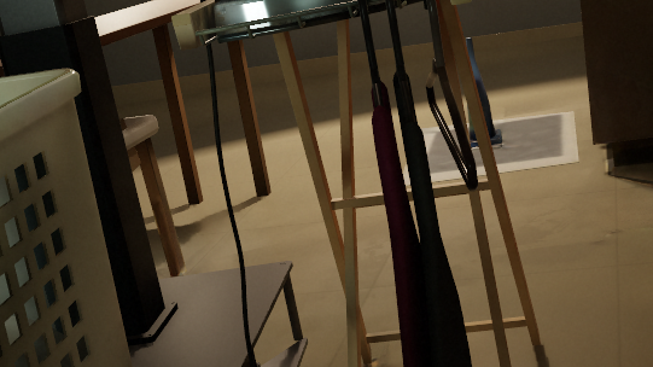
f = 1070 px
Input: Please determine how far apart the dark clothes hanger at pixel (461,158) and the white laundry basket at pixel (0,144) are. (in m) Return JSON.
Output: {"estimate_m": 0.57}
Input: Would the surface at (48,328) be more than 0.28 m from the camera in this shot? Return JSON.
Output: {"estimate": true}
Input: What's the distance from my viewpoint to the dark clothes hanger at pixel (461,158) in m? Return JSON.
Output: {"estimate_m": 1.10}
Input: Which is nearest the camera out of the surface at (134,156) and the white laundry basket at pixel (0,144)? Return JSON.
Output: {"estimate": "white laundry basket at pixel (0,144)"}
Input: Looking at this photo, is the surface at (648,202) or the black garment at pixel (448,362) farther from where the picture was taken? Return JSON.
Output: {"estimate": "surface at (648,202)"}
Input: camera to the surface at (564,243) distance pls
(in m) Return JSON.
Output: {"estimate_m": 2.93}
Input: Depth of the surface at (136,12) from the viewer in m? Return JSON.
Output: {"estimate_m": 3.42}
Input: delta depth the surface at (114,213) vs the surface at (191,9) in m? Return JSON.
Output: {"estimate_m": 0.66}
